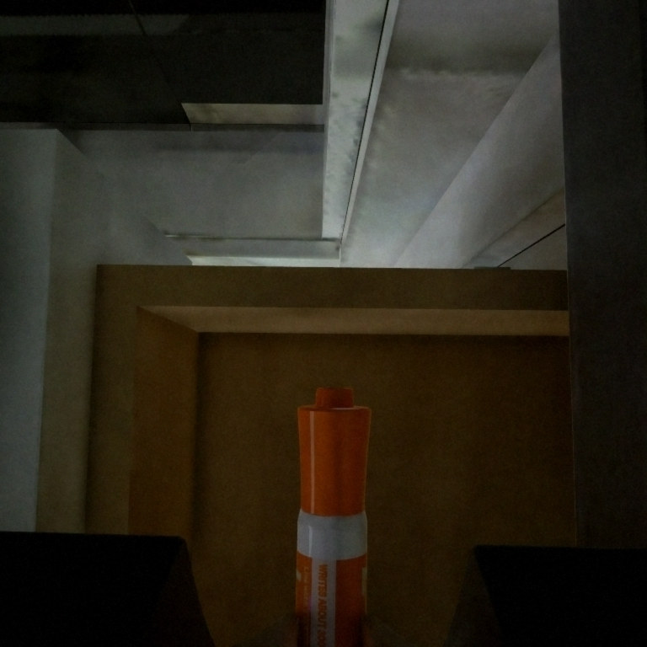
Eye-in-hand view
> What distance separates point (x=255, y=396) from the camera? I need it in m.
0.259
> What distance separates point (x=569, y=56) from the camera? I need it in m.
0.135
> What distance separates point (x=282, y=447) from the camera? I need it in m.
0.258
> What distance separates point (x=69, y=397) from the camera? I need it in m.
0.154
> What distance separates point (x=547, y=287) from the camera? I need it in m.
0.173
> What distance separates point (x=558, y=232) from the camera? I need it in m.
0.250
